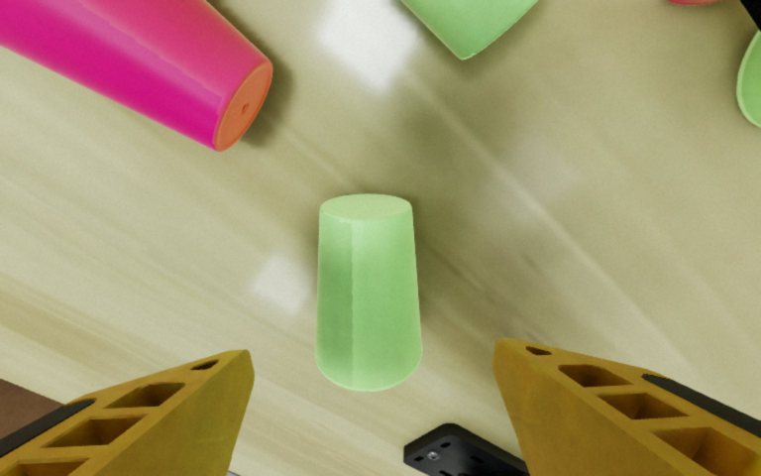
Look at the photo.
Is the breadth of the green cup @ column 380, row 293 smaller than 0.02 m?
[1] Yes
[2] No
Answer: [2] No
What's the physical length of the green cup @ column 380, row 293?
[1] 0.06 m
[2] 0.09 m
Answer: [2] 0.09 m
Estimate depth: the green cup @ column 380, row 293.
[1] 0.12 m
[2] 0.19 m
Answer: [1] 0.12 m
